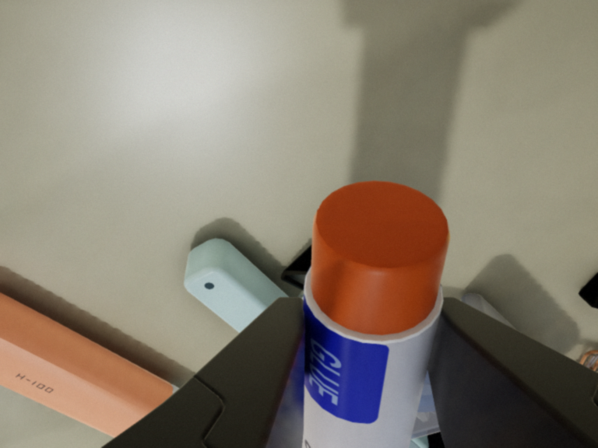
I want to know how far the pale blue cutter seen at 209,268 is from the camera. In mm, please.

160 mm.

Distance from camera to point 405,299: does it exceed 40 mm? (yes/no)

Yes.

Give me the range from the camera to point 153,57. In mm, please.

135 mm.

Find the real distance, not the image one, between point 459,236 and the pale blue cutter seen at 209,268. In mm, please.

64 mm.

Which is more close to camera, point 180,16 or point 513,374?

Point 513,374.

